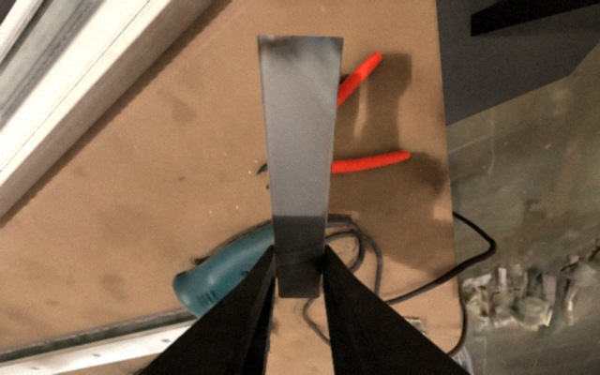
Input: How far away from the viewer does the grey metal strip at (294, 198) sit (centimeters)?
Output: The estimated depth of the grey metal strip at (294, 198) from the camera is 7.7 centimetres.
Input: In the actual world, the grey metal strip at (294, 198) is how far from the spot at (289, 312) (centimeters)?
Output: Measured in 3D, the distance from the grey metal strip at (294, 198) to the spot at (289, 312) is 32.3 centimetres.
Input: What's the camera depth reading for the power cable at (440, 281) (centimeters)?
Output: The z-distance from the camera to the power cable at (440, 281) is 27.3 centimetres.
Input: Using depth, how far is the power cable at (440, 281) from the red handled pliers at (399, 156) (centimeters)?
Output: Going straight from the power cable at (440, 281) to the red handled pliers at (399, 156) covers 21.4 centimetres.
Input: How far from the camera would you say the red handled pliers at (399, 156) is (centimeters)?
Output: Relative to the camera, the red handled pliers at (399, 156) sits at a depth of 18.4 centimetres.
